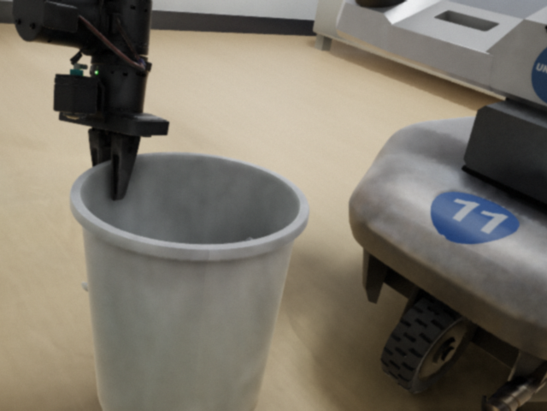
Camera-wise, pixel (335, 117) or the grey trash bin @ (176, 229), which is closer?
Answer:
Comparing how far pixel (335, 117) and the grey trash bin @ (176, 229) are from the camera, the nearer is the grey trash bin @ (176, 229).
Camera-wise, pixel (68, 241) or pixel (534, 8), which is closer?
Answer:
Comparing how far pixel (68, 241) and pixel (534, 8) are from the camera, the nearer is pixel (68, 241).
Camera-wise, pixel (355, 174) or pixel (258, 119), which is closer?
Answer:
Comparing how far pixel (355, 174) and pixel (258, 119) are from the camera, the nearer is pixel (355, 174).
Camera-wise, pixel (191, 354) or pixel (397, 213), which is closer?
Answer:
Comparing how far pixel (191, 354) and pixel (397, 213) are from the camera, the nearer is pixel (191, 354).
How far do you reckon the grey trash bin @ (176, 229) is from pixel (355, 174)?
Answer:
The grey trash bin @ (176, 229) and pixel (355, 174) are 83.7 centimetres apart.
